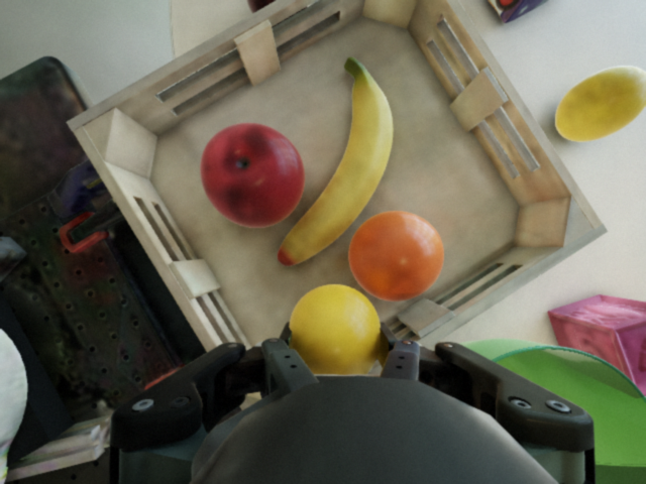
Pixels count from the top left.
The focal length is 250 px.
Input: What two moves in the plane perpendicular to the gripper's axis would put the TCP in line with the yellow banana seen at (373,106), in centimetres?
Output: right 3.3 centimetres, up 17.6 centimetres
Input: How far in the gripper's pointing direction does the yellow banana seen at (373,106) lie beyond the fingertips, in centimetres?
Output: 2.5 centimetres
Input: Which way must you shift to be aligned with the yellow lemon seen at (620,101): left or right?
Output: right
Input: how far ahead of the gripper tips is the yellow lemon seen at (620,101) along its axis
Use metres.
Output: 0.019 metres
